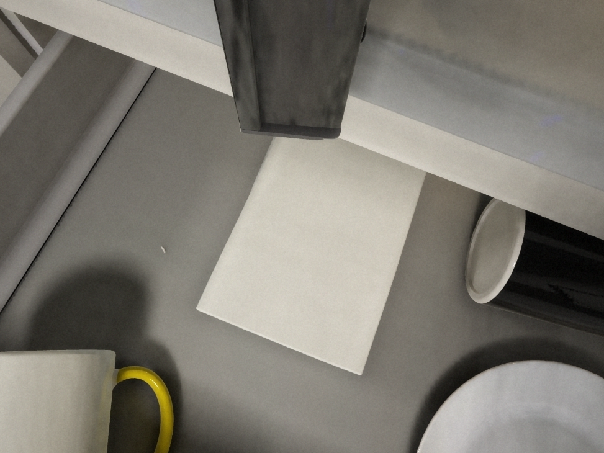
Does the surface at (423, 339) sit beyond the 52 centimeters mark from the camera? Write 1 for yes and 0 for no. 0
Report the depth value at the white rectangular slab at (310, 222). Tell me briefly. 26.9 centimeters.
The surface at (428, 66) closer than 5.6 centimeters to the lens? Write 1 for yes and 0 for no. 0
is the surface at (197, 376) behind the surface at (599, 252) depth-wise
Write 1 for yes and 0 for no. 1
